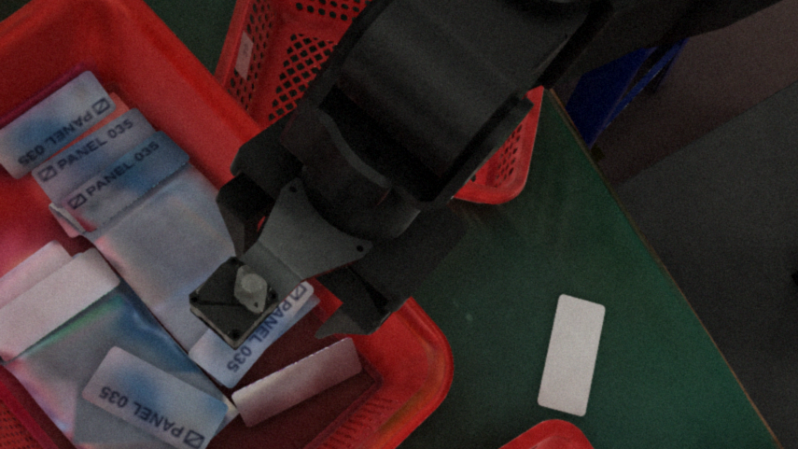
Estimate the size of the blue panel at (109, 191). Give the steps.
Actual size ≈ 8.3 cm
Edge pixels: (74, 218), (175, 143)
Apparent size = √((175 - 74)² + (218 - 143)²) = 126 px
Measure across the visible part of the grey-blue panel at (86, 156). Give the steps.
Actual size ≈ 8.4 cm
Edge pixels: (44, 191), (141, 113)
Apparent size = √((141 - 44)² + (191 - 113)²) = 124 px
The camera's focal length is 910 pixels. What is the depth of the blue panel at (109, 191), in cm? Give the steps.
Distance from the camera = focal length · actual size / apparent size = 910 · 8.3 / 126 = 59.9 cm
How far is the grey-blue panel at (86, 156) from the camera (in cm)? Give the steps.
Distance from the camera = focal length · actual size / apparent size = 910 · 8.4 / 124 = 61.6 cm
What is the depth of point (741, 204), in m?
1.281
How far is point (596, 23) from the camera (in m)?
0.412
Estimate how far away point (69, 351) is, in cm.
57.3
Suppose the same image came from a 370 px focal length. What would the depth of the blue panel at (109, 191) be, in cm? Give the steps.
Distance from the camera = focal length · actual size / apparent size = 370 · 8.3 / 126 = 24.4 cm
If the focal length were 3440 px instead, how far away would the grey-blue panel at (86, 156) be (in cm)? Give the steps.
Distance from the camera = focal length · actual size / apparent size = 3440 · 8.4 / 124 = 233.0 cm
